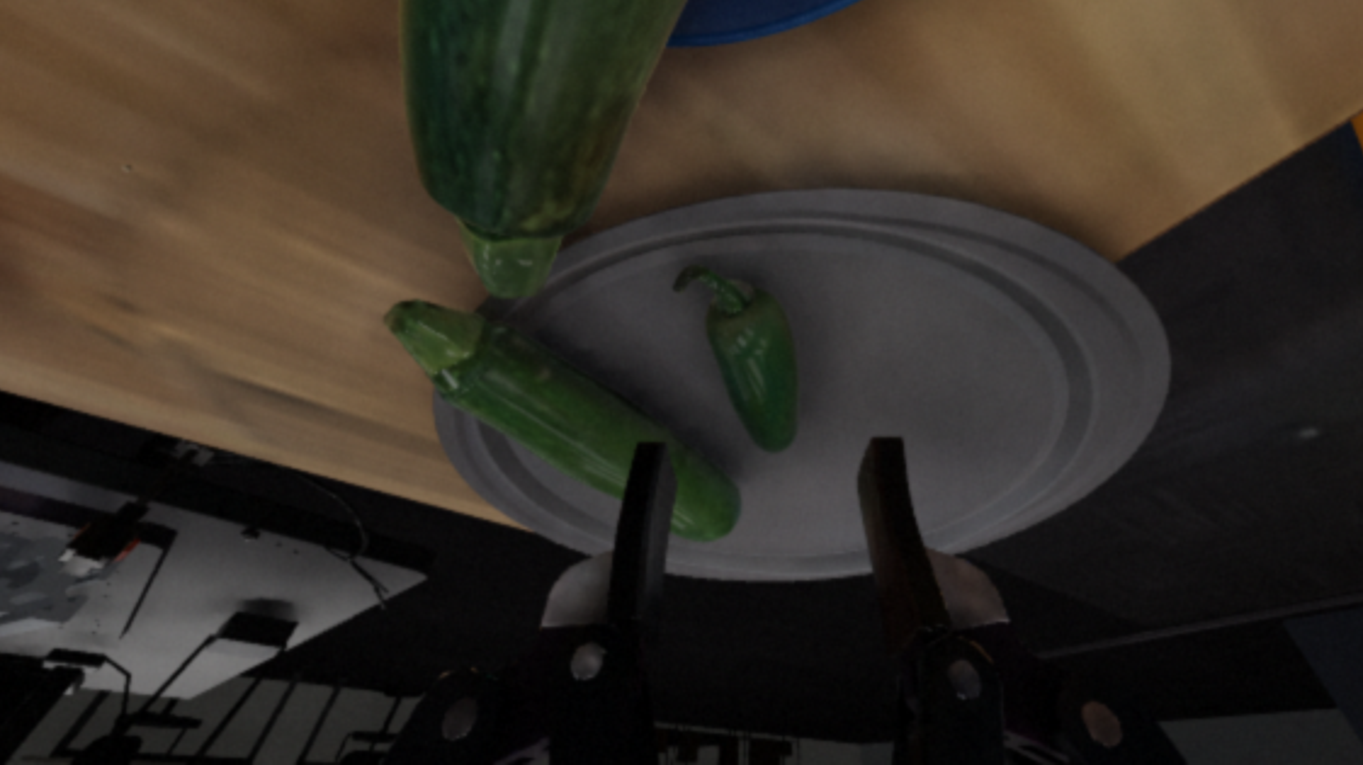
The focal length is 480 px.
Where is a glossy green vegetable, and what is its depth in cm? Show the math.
Position in the image: (766, 387)
Endpoints: (719, 366), (791, 329)
Apparent size = sqrt((791 - 719)^2 + (366 - 329)^2) = 81 px
Physical size: about 2.9 cm
Depth = focal length * physical size / apparent size = 480 * 2.9 / 81 = 17.2 cm
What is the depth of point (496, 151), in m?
0.079
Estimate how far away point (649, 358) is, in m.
0.209
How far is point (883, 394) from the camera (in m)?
0.224
